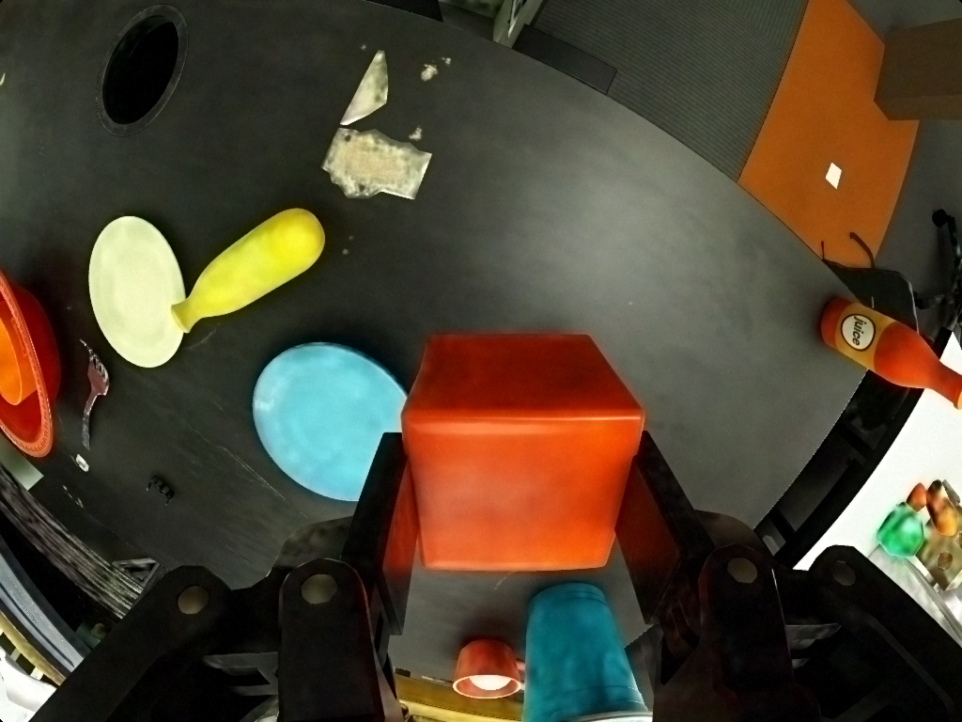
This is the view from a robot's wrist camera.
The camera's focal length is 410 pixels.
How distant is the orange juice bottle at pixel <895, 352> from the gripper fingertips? around 209 millimetres
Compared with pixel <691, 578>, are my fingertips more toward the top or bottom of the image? top
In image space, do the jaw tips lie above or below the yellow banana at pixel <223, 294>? below
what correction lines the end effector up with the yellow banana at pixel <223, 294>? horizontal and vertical 130 millimetres to the left, then 21 millimetres up
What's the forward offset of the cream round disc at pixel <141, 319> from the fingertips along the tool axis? around 117 millimetres
